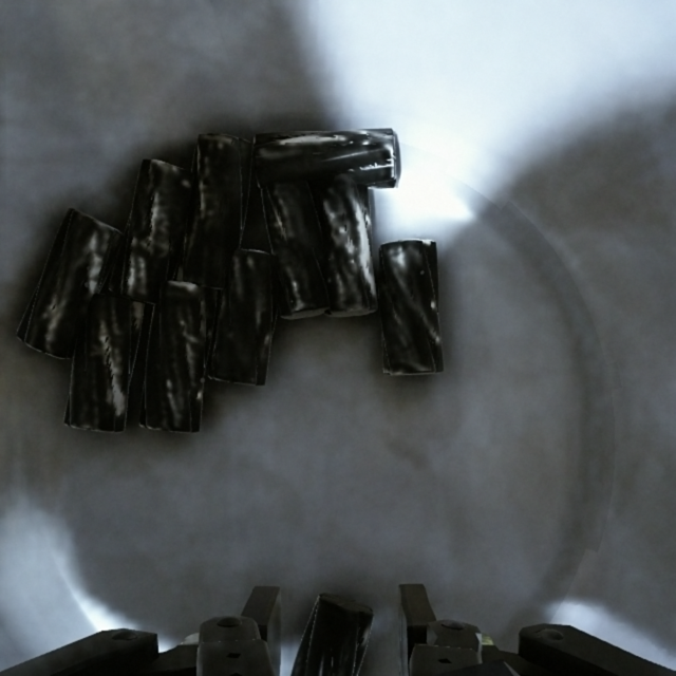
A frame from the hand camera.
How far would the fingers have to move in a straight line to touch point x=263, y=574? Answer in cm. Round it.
3

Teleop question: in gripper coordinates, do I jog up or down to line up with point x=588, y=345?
up

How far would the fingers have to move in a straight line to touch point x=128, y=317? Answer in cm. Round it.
10

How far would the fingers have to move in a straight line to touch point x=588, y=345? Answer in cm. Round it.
11

